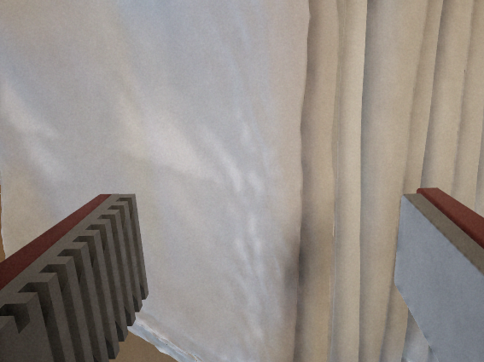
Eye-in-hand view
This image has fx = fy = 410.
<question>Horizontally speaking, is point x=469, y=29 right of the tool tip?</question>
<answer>yes</answer>
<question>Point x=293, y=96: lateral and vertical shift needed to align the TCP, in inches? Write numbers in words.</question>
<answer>zero inches right, then one inch up</answer>
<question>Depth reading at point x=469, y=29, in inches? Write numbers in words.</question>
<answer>four inches</answer>
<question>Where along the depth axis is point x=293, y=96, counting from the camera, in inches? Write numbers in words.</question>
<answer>three inches</answer>
